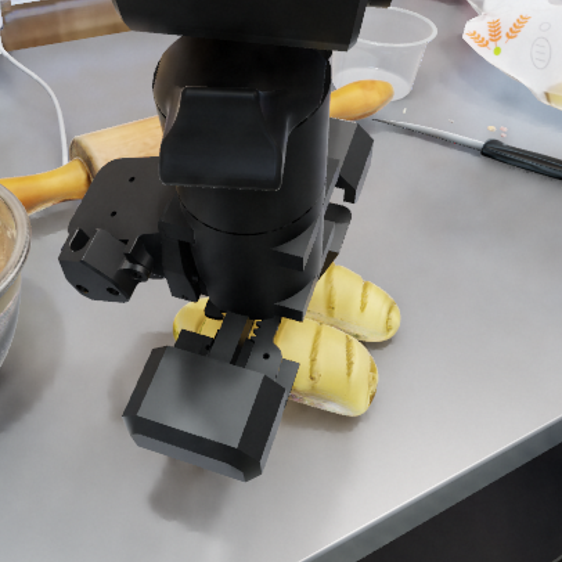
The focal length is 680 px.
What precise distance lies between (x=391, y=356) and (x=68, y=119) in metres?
0.383

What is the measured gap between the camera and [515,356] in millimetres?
438

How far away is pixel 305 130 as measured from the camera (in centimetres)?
21.3

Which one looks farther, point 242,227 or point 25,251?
point 25,251

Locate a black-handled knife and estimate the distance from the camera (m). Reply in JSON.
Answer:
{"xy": [535, 158], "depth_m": 0.614}

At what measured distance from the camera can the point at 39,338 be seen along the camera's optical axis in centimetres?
41.1

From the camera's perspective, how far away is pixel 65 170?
478 mm

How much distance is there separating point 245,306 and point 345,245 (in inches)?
9.23

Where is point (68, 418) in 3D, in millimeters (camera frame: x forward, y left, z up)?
(366, 118, -77)

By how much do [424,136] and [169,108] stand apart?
49.2 cm

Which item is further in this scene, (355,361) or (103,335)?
(103,335)

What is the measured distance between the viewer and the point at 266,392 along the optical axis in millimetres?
275

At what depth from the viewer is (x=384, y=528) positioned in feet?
1.137

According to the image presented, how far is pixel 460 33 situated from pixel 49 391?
69.6cm

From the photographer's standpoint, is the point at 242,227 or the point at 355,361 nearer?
the point at 242,227

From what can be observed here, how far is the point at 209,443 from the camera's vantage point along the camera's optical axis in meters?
0.262

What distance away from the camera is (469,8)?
934mm

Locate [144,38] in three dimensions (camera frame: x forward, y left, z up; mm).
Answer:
(782, 155, 273)
